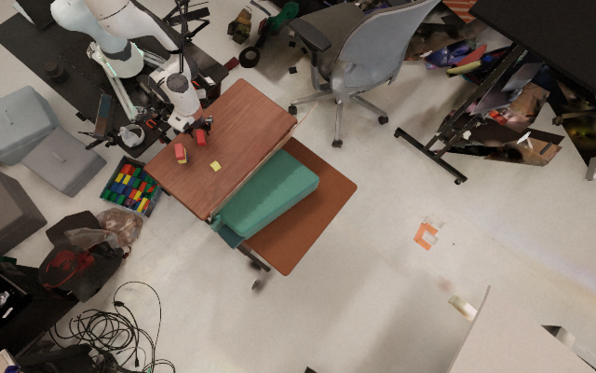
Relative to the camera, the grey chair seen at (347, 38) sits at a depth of 150 cm.
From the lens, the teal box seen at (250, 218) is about 133 cm away.
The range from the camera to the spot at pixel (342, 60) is 164 cm.
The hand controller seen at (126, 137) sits 141 cm from the camera.
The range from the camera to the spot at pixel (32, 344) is 161 cm.
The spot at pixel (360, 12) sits 202 cm from the camera.
